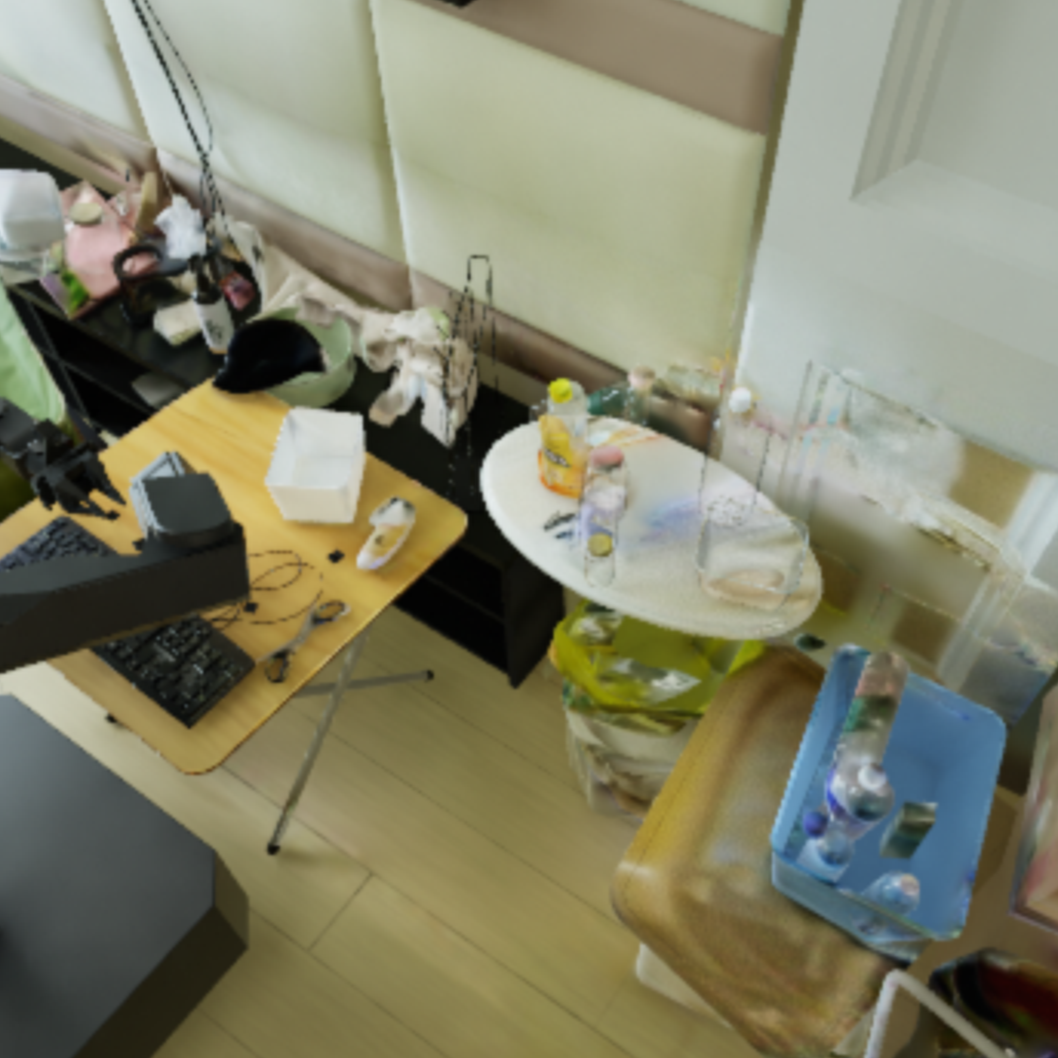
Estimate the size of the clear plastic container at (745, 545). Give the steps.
Real size ≈ 14.6 cm
Edges: (698, 543), (802, 569)
Apparent size = sqrt((802 - 698)^2 + (569 - 543)^2) = 107 px
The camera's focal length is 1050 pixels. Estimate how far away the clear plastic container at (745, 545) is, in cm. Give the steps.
Distance from the camera = focal length * real size / apparent size = 1050 * 14.6 / 107 = 143.3 cm
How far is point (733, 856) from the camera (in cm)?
154.9
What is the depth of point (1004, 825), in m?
1.642
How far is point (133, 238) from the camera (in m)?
2.146
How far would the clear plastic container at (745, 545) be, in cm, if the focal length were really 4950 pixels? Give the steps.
Distance from the camera = focal length * real size / apparent size = 4950 * 14.6 / 107 = 675.4 cm
